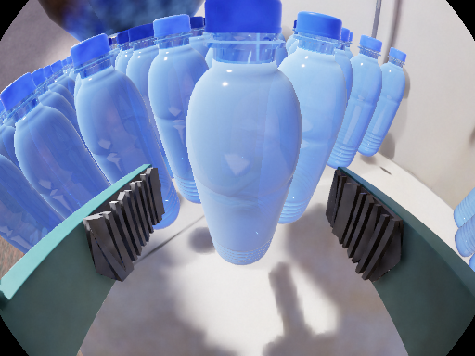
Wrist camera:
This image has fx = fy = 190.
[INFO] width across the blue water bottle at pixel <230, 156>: 49mm.
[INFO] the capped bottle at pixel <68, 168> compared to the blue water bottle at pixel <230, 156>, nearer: The blue water bottle.
